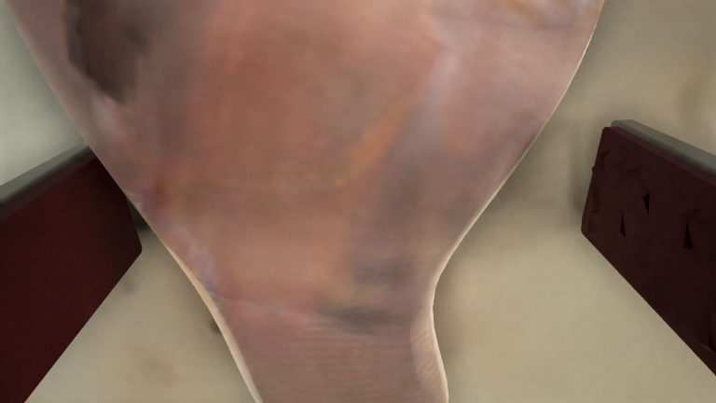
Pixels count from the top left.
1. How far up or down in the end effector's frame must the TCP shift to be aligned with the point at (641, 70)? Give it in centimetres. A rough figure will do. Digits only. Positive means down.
-2
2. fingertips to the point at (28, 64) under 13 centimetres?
yes
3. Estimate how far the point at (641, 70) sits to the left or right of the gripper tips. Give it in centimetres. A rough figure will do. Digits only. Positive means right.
5
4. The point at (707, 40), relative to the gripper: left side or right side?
right
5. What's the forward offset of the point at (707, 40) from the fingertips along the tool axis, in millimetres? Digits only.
12
